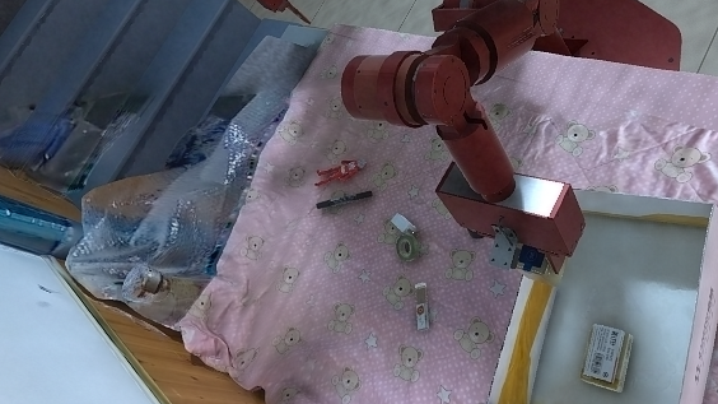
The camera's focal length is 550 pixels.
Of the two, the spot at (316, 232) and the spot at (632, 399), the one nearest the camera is the spot at (632, 399).
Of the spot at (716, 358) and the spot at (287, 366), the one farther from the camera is the spot at (287, 366).
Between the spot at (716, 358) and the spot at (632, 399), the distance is 4.7 inches.
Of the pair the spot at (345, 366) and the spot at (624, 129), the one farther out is the spot at (345, 366).
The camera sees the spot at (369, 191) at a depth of 44.6 inches.
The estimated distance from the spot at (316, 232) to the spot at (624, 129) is 25.8 inches.
